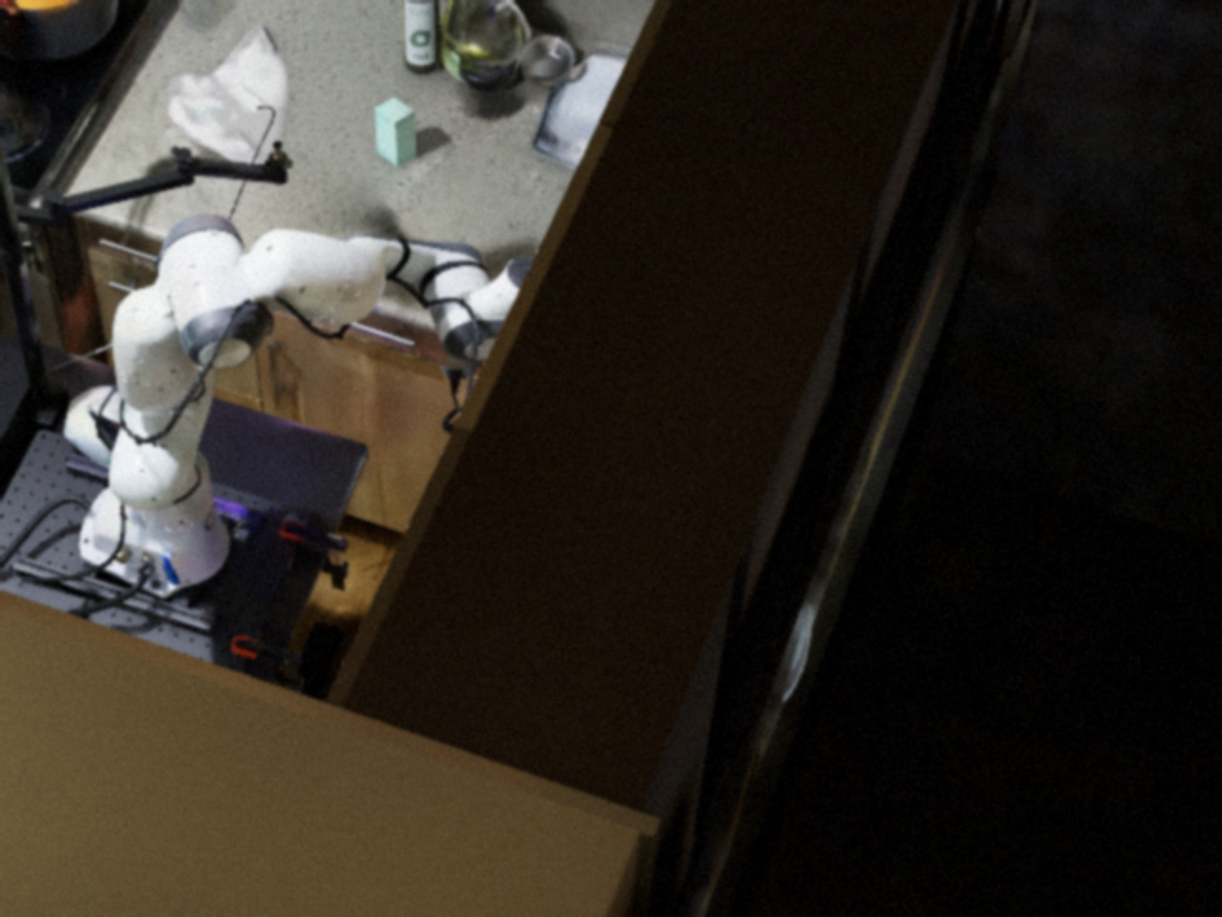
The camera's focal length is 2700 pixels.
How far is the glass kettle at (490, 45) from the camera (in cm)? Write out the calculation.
Physical size ≈ 13.4 cm
Edge pixels: (441, 45), (521, 45)
Apparent size = 521 − 441 = 80 px
Depth = focal length × physical size ÷ apparent size = 2700 × 13.4 ÷ 80 = 452.2 cm
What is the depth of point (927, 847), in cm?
479.2
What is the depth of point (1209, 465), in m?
4.963
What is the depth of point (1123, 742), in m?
4.920
